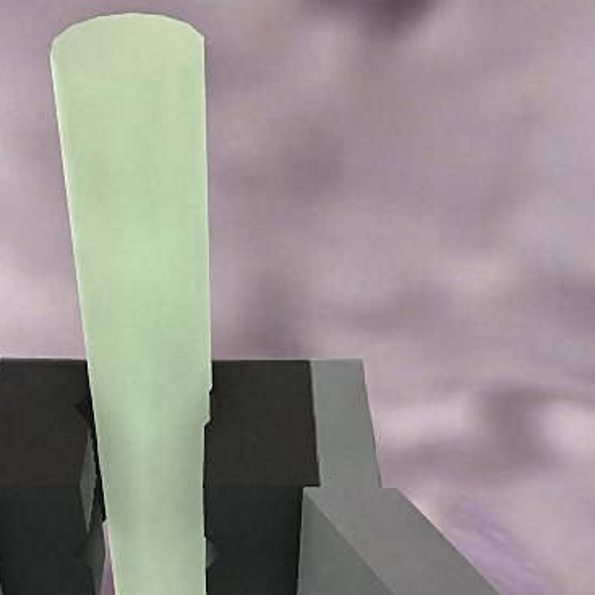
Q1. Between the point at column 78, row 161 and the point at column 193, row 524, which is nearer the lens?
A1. the point at column 78, row 161

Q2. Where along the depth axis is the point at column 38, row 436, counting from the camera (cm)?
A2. 8.7 centimeters

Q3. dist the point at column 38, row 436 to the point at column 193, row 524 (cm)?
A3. 2.0 centimeters

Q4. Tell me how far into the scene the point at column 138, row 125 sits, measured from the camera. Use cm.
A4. 7.0 centimeters

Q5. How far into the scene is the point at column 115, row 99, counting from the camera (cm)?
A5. 6.9 centimeters

